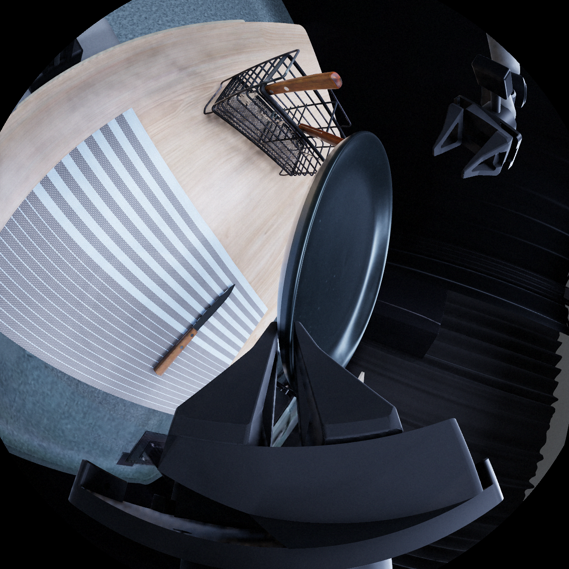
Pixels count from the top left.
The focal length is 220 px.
[INFO] depth of the black plate at (347, 222): 6.4 inches
[INFO] depth of point (307, 415): 3.4 inches
[INFO] depth of the black wire utensil basket at (281, 110): 7.9 inches
[INFO] depth of point (146, 382): 11.3 inches
[INFO] depth of the knife at (166, 364): 11.7 inches
[INFO] depth of point (218, 43): 7.5 inches
[INFO] point (307, 415) → the knife at (166, 364) length: 11.7 inches
